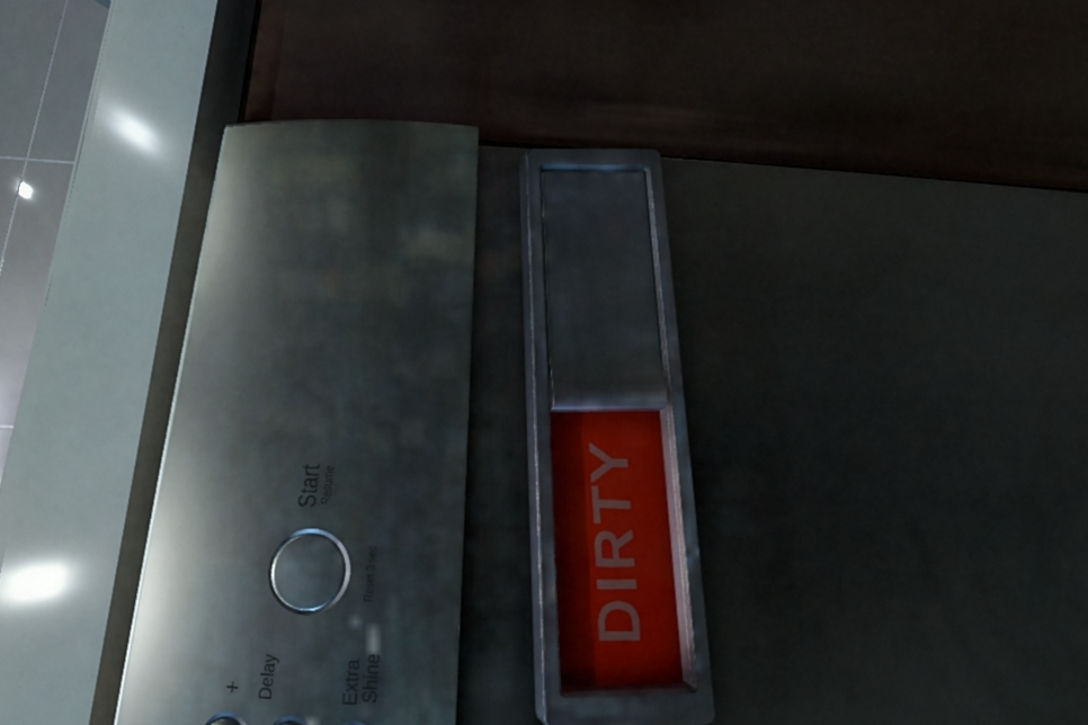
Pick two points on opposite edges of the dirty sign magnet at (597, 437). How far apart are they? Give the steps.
Actual size ≈ 4.9 cm
Endpoints: (527, 440), (688, 435)
Size in the image = √((688 − 527)² + (440 − 435)²) = 161 px
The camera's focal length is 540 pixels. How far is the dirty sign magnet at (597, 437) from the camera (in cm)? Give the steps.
Depth = focal length × actual size ÷ size in the image = 540 × 4.9 ÷ 161 = 16.4 cm
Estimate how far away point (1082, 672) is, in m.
0.17
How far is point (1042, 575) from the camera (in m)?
0.18
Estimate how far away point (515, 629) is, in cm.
15.9
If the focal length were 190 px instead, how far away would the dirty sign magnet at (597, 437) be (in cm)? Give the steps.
Depth = focal length × actual size ÷ size in the image = 190 × 4.9 ÷ 161 = 5.8 cm
